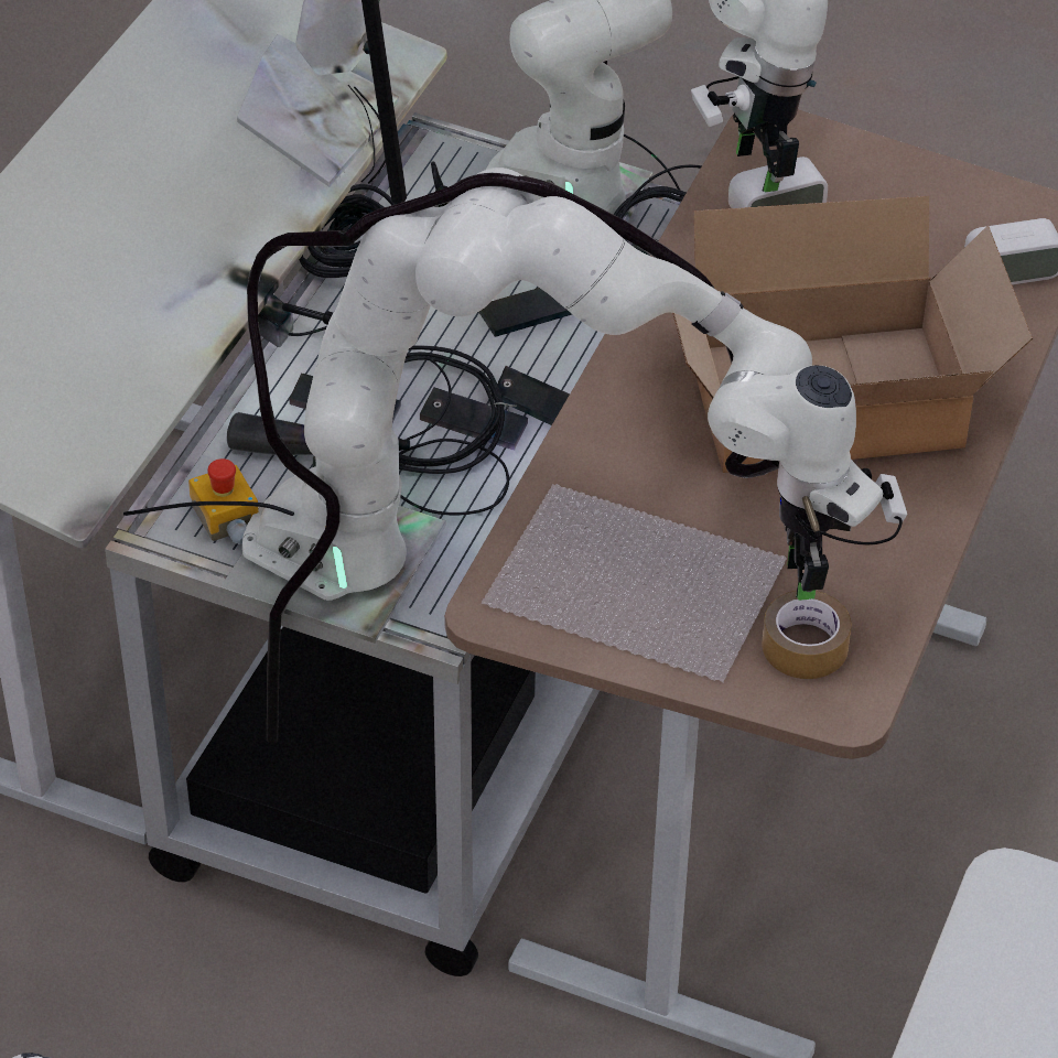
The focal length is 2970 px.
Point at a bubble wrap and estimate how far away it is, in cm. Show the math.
Position in the image: (572, 559)
Endpoints: (516, 542), (754, 619)
Apparent size = sqrt((754 - 516)^2 + (619 - 542)^2) = 250 px
True size: about 33.9 cm
Depth = focal length * true size / apparent size = 2970 * 33.9 / 250 = 402.7 cm
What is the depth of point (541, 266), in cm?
354.6
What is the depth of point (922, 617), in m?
3.91
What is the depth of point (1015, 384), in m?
4.23
